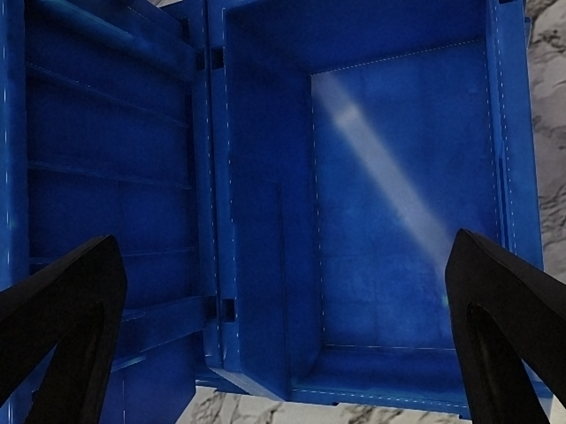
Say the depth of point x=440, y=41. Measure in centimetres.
Somewhere near 31 centimetres.
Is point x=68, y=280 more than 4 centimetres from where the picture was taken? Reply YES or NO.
YES
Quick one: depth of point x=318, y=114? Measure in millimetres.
Point x=318, y=114 sits about 348 millimetres away.
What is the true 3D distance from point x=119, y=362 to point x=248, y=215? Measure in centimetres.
Just about 11 centimetres.
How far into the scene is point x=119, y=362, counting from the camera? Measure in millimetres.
184 millimetres.
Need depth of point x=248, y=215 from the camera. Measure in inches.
Maybe 10 inches.
